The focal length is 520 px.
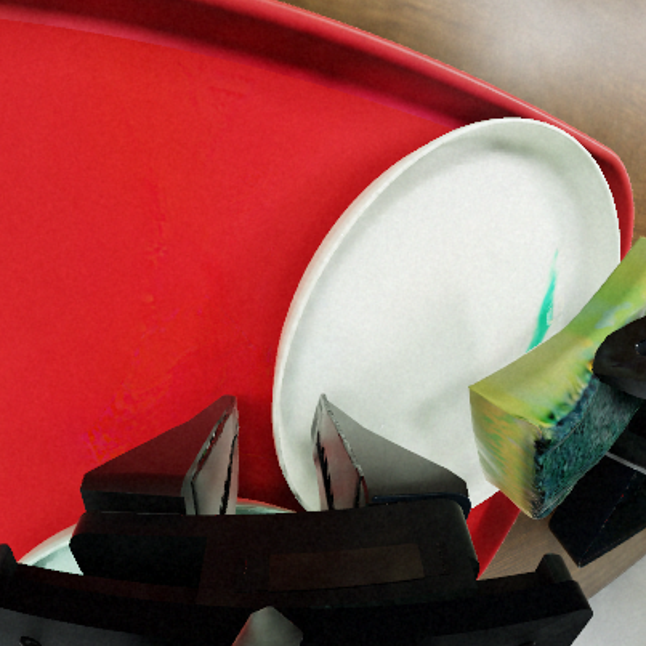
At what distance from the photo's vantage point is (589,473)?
344 mm

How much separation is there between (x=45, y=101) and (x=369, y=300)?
12.4 cm

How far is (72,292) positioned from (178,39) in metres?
0.078

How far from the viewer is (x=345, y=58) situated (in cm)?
13.6

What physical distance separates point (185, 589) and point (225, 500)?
60 millimetres

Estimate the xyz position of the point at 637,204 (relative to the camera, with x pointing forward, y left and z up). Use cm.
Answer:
(26.2, -18.6, 6.4)

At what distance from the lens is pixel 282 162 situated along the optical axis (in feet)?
0.497

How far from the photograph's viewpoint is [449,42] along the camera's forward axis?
16.4cm

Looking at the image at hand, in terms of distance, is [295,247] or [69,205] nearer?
[69,205]

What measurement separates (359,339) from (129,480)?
0.377 ft

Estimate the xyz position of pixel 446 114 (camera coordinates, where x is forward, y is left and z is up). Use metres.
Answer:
(0.170, -0.045, 0.072)

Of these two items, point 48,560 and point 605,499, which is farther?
point 605,499

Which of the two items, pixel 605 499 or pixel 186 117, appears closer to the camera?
pixel 186 117

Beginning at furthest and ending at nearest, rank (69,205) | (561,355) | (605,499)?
(605,499) > (561,355) > (69,205)

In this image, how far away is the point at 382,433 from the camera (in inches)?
8.53

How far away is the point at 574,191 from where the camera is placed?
20.9cm

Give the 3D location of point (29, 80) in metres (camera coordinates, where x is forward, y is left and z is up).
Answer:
(0.108, 0.075, 0.062)

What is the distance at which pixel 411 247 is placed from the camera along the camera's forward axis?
0.183m

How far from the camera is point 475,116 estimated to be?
0.171 meters

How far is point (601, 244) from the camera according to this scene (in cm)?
22.4

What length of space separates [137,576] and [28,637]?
0.025m

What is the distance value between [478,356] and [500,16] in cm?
14.4

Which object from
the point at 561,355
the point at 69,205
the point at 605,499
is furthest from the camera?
the point at 605,499
